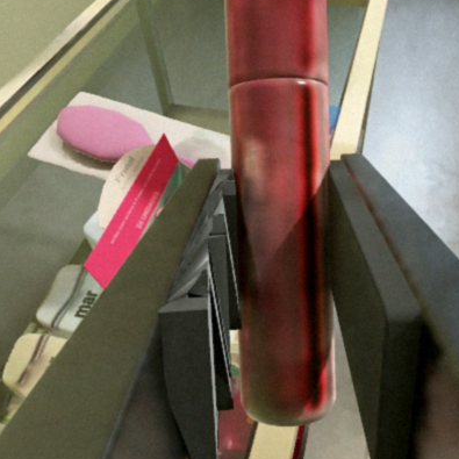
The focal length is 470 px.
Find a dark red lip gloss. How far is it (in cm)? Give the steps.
Position in the image: (305, 344)
Edges: (277, 78), (287, 426)
Size in the image = sqrt((287 - 277)^2 + (426 - 78)^2) = 348 px
Real size ≈ 5.5 cm
Depth = focal length * real size / size in the image = 470 * 5.5 / 348 = 7.4 cm
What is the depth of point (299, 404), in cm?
7.5
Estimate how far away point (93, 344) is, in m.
0.034
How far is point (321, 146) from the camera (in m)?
0.075
